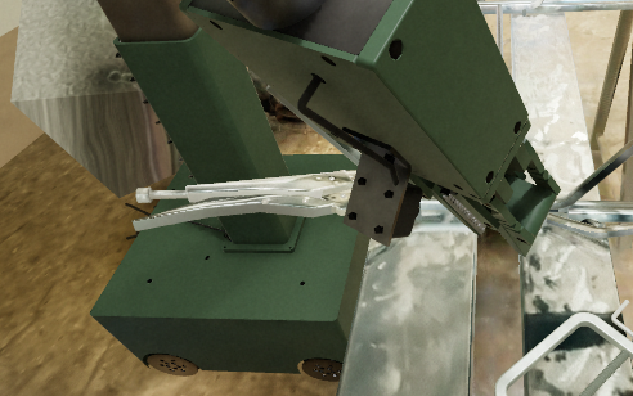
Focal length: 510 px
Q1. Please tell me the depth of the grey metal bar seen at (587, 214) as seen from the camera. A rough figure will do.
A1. approximately 42 cm

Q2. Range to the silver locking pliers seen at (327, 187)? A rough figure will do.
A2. approximately 48 cm

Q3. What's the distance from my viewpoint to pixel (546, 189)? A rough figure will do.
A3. approximately 23 cm

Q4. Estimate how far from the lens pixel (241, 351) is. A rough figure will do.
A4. approximately 129 cm

